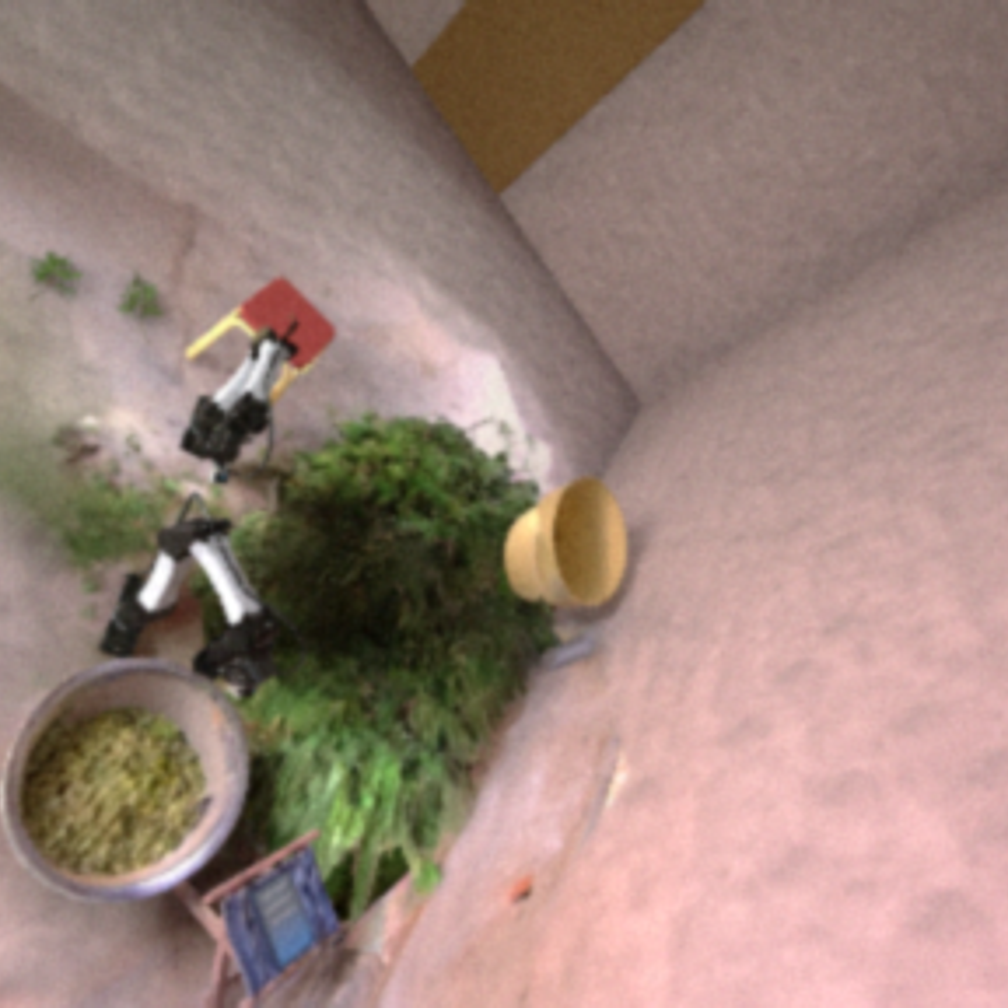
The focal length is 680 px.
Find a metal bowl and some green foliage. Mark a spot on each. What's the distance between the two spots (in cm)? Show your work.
Metal bowl: at (194, 701), depth ≈ 158.0 cm
Green foliage: at (491, 523), depth ≈ 236.9 cm
Difference in the image plane ≈ 76.3 cm
Depth difference = 236.9 − 158.0 = 78.9 cm
Total distance = √(difference in the image plane² + depth difference²) = √(76.3² + 78.9²) = 109.8 cm
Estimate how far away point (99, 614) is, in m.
1.603
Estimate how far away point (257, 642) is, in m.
1.368
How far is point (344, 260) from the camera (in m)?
2.897
